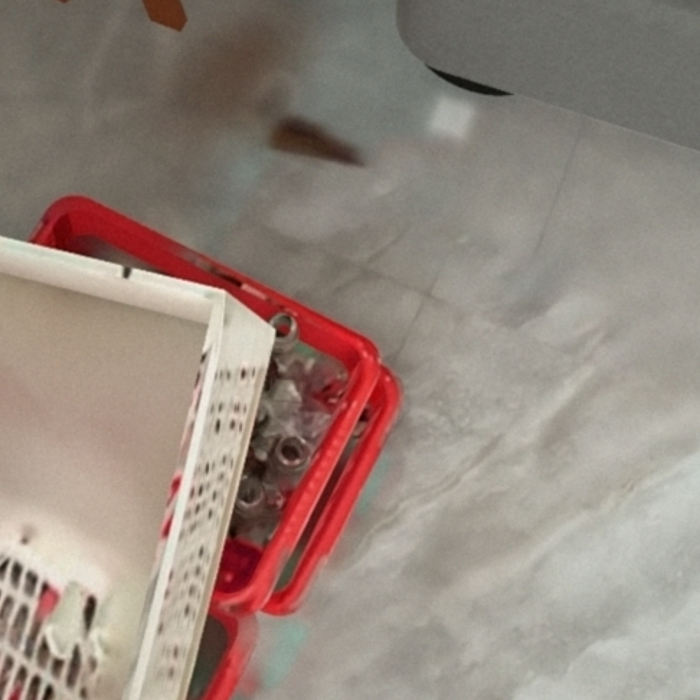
The range from the camera to the white plastic basket at (x=87, y=487) is 1.94 m.
From the look of it, the spot at pixel (x=13, y=254) is 1.88 m from the camera.
The depth of the spot at pixel (x=66, y=301) is 1.98 m.
Looking through the camera, the spot at pixel (x=559, y=58) is about 2.16 m away.
The z-distance from the camera to the spot at pixel (x=130, y=452) is 1.94 m.
From the lens, the spot at pixel (x=275, y=343) is about 2.04 m away.
Measured from the camera, the spot at pixel (x=373, y=363) is 2.02 m away.
The real-world distance between the spot at pixel (x=130, y=452) and the spot at pixel (x=18, y=656) is approximately 0.19 m.
